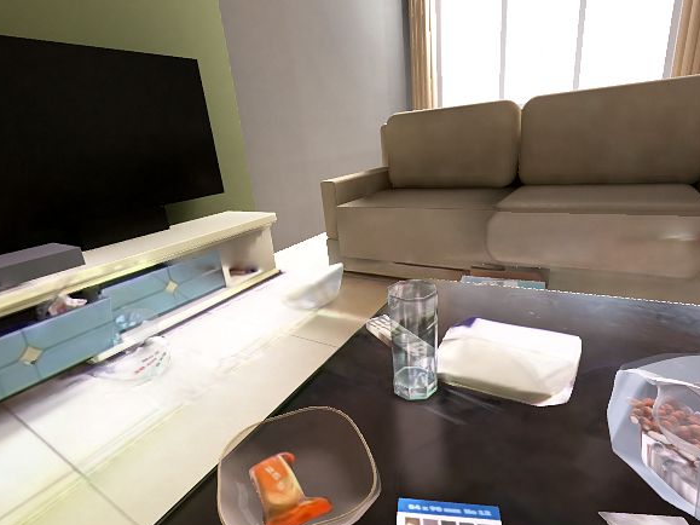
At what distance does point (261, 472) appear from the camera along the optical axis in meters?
0.374

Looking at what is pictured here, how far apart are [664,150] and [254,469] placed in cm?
202.9

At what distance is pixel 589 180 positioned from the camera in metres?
1.813

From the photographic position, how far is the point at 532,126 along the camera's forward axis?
1865mm

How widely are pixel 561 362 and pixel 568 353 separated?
0.020m

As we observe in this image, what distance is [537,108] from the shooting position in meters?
1.832

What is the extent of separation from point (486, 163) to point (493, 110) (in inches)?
10.40

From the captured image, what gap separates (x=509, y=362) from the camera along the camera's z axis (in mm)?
483

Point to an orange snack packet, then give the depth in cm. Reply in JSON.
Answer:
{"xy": [289, 512], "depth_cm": 33.8}

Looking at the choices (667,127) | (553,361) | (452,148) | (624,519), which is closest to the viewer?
(624,519)

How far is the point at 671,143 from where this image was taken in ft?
5.239

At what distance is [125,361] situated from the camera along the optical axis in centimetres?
144.7

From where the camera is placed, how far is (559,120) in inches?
70.70

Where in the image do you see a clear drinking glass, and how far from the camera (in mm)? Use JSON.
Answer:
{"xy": [412, 317], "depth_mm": 458}

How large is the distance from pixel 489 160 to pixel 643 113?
0.666m

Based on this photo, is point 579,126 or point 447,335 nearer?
point 447,335

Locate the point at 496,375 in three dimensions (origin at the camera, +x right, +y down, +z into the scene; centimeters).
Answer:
(19.1, 14.8, 48.8)

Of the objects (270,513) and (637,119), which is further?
(637,119)

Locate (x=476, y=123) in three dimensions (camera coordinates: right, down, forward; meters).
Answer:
(0.674, -0.729, 2.003)
